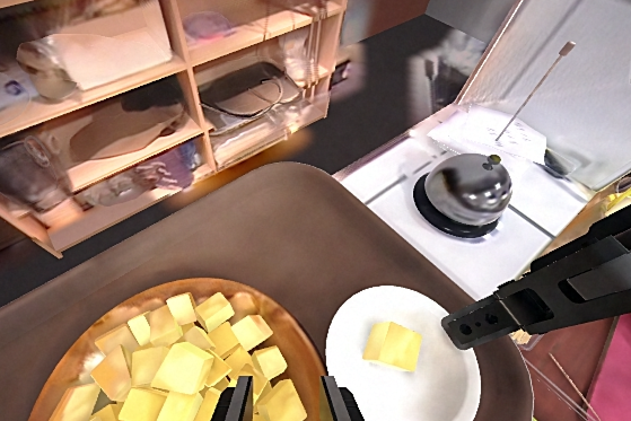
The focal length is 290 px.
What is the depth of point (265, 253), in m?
0.277
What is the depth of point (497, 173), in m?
0.271
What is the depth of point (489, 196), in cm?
26.8
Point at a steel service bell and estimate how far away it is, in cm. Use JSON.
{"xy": [467, 203], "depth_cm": 27.4}
